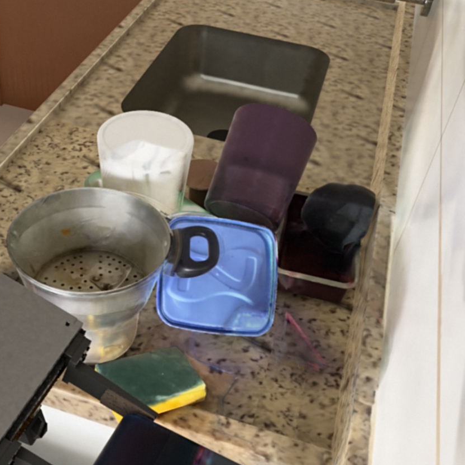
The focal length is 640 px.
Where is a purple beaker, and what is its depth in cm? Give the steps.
Location: (269, 136)
Edge pixels: (221, 152), (300, 180)
Size in pixels = sqrt((300 - 221)^2 + (180 - 152)^2) = 84 px
Real size: about 11.8 cm
Depth = focal length * real size / size in pixels = 640 * 11.8 / 84 = 89.9 cm
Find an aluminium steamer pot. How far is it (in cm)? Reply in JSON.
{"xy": [113, 310], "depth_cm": 68.9}
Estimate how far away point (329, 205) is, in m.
0.906
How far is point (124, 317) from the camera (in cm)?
71.8
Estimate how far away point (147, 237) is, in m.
0.782
